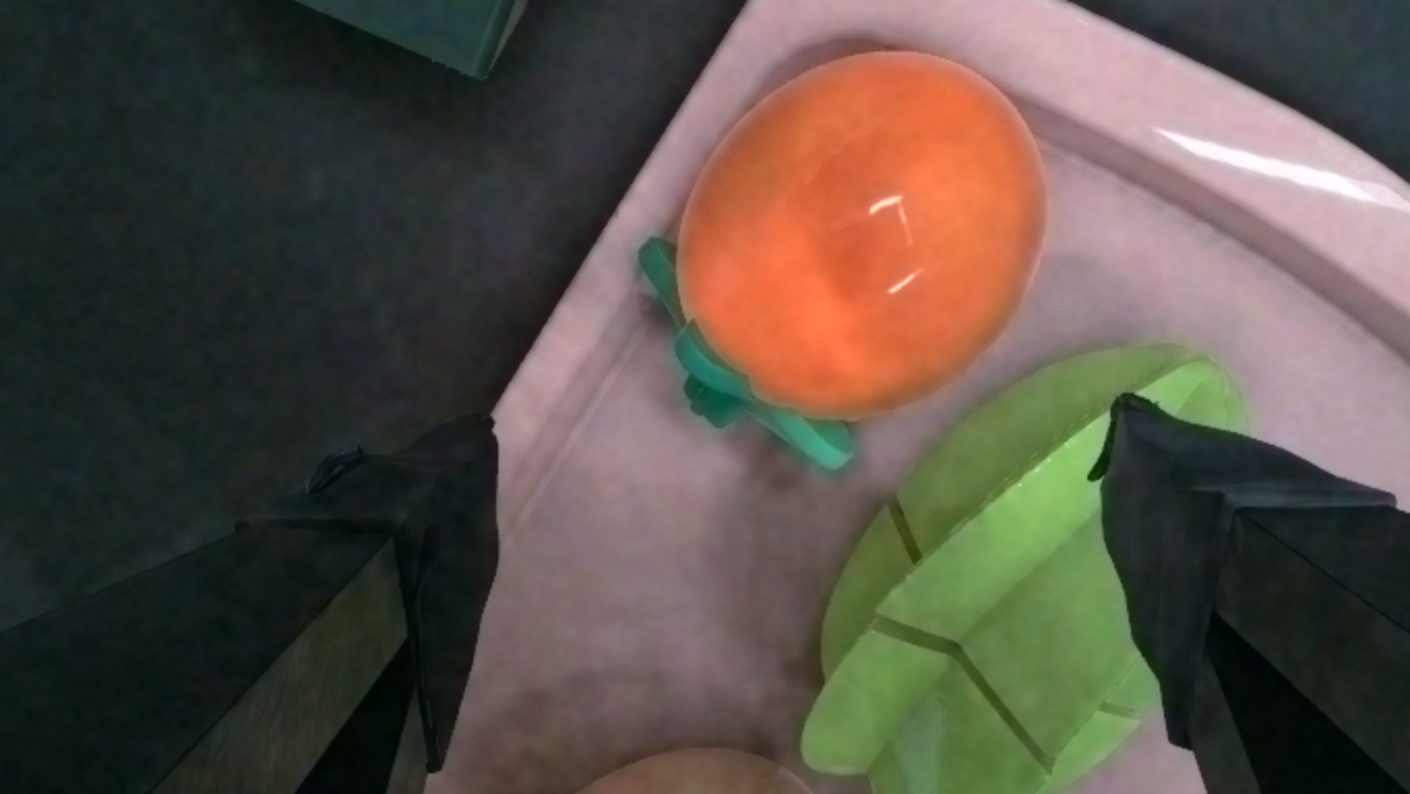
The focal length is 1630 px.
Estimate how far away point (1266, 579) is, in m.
0.11
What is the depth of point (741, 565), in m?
0.24
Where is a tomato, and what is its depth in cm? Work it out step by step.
Position in the image: (881, 193)
Edges: (687, 369), (1020, 115)
Span in pixels = √((1020 - 687)² + (369 - 115)²) = 419 px
True span ≈ 4.8 cm
Depth = focal length · true span / span in pixels = 1630 · 4.8 / 419 = 18.7 cm
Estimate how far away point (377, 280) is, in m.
0.23
